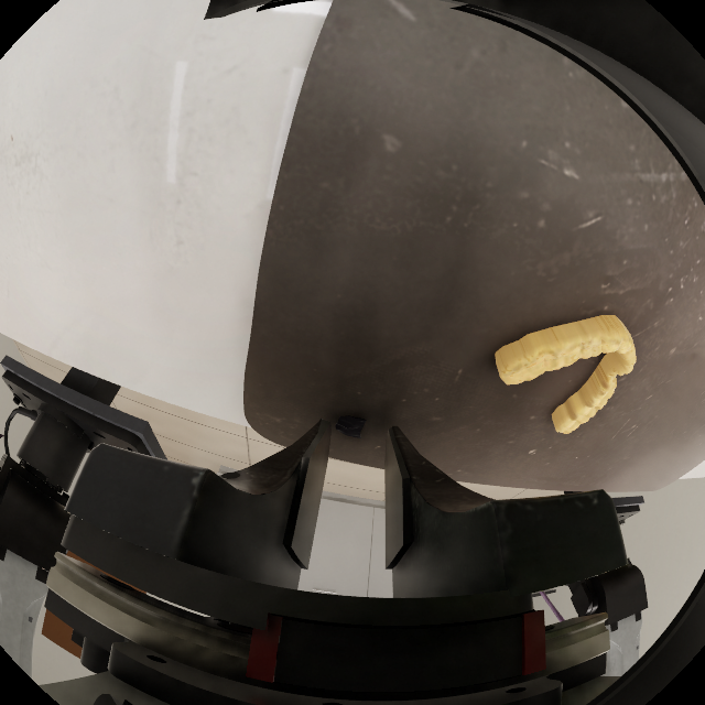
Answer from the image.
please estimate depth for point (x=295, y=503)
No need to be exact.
8 cm
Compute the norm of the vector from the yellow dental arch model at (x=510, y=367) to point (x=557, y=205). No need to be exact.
6 cm
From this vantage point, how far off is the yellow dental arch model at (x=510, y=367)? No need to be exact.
10 cm
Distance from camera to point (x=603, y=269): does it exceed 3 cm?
Yes
